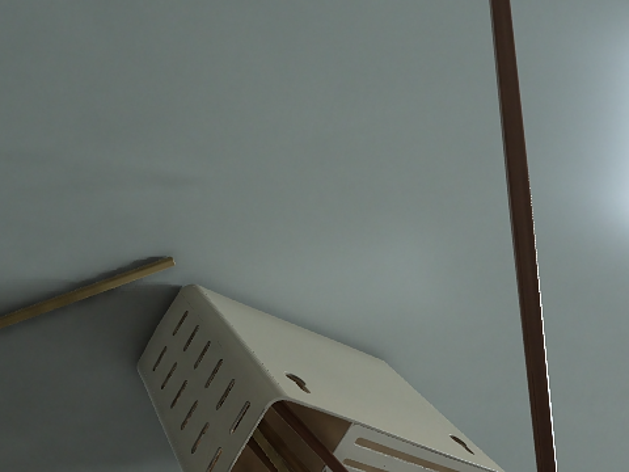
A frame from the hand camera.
**Pick the farther one: the surface at (173, 320) or the surface at (271, 366).**
The surface at (173, 320) is further away.

**does the camera sit more than 90 centimeters from the yellowish brown chopstick near (164, 262)**
No

**If you measured from the camera, would the surface at (247, 382) or the surface at (338, 350) be closer?**
the surface at (247, 382)

**The surface at (188, 399) — depth?**
Approximately 38 centimeters.

**What's the depth of the surface at (469, 458) in this frame?**
40 centimeters.

